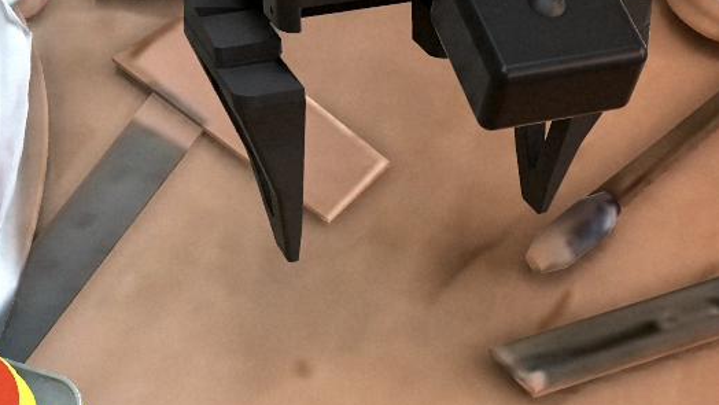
What's the distance to the grey knife at (535, 363) from the camera position?
[A] 32.1 centimeters
[B] 56.6 centimeters
Answer: B
Along the viewing direction, how far away is the surface at (254, 146)?
[A] 22.5 centimeters
[B] 44.2 centimeters
Answer: B
Does the surface at (564, 265) lie farther from the camera than the surface at (302, 116)?
[A] Yes
[B] No
Answer: A
Let me know the depth of the long steel ruler at (142, 162).
[A] 62.6 centimeters
[B] 132.1 centimeters
[C] 278.7 centimeters
[D] 29.7 centimeters
Answer: A
